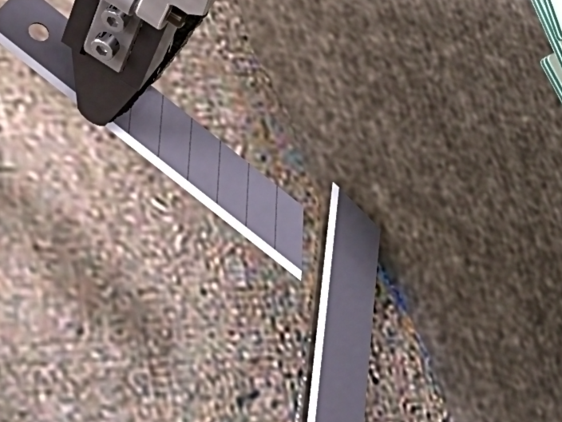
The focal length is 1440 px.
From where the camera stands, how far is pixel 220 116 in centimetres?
42.3

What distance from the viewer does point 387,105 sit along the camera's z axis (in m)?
0.459

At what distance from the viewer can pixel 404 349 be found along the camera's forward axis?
1.395 ft

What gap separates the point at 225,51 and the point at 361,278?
80 mm

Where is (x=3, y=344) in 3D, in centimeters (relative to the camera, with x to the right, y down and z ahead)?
(-6.9, 3.3, 36.1)

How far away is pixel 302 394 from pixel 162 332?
4.5cm

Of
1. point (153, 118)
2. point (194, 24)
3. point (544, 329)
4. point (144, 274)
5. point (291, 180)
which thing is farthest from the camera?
point (544, 329)

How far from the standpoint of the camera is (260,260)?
411 millimetres

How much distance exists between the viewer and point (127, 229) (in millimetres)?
392

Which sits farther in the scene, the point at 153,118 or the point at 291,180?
the point at 291,180

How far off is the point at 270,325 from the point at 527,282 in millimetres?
101

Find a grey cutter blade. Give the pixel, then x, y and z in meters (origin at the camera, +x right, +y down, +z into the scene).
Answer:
[274, 208], at (-0.002, -0.001, 0.360)

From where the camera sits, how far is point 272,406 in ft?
1.295

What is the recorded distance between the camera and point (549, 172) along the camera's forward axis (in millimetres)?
486

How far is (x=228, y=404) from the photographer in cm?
38.8

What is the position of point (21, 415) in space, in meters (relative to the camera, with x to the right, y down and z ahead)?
(-0.064, 0.050, 0.357)

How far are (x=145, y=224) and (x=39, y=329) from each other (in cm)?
4.5

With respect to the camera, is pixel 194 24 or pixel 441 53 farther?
pixel 441 53
